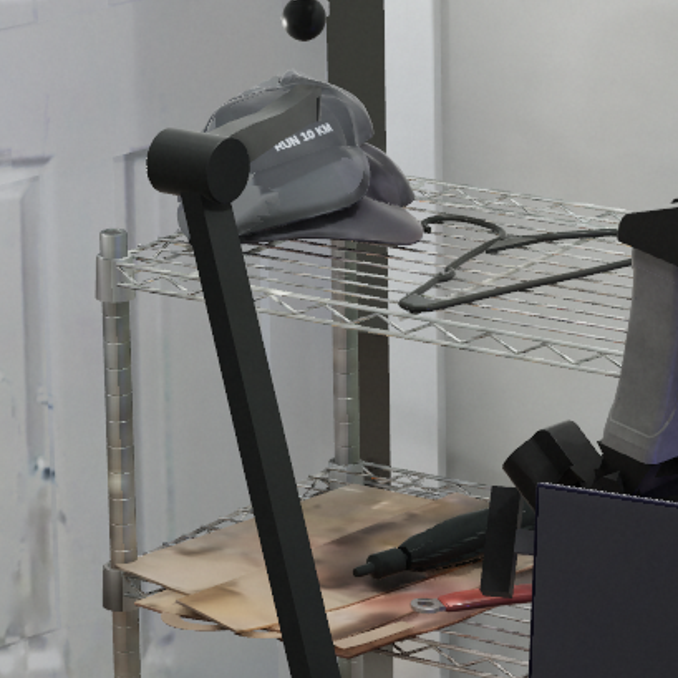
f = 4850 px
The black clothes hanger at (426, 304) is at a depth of 428 cm.
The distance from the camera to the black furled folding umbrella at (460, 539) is 448 cm.
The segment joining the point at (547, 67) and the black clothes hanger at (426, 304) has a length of 63 cm.
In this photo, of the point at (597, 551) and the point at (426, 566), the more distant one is the point at (426, 566).
